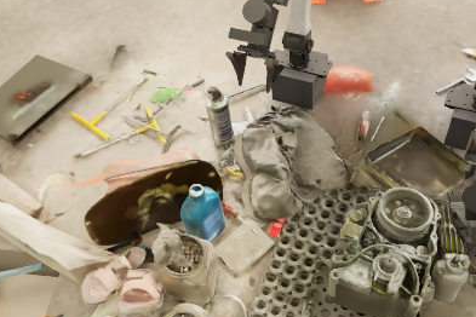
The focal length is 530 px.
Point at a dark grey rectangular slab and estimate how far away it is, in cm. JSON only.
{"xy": [41, 96], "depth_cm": 194.8}
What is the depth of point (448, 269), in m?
1.07
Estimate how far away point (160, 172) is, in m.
1.38
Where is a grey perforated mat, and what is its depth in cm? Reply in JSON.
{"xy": [285, 261], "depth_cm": 139.8}
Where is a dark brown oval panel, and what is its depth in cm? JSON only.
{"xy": [132, 195], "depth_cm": 140.9}
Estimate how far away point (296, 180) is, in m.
1.50
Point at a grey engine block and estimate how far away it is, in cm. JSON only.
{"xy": [376, 259], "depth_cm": 111.5}
